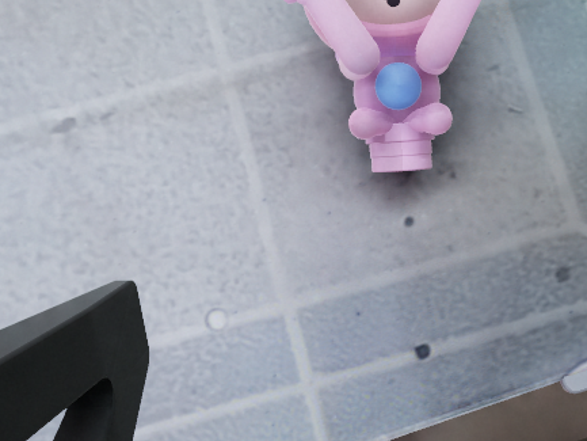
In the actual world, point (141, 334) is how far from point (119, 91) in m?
0.201 m
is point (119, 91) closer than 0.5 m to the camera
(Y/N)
Y
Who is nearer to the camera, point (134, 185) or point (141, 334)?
point (141, 334)
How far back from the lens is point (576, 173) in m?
0.274 m
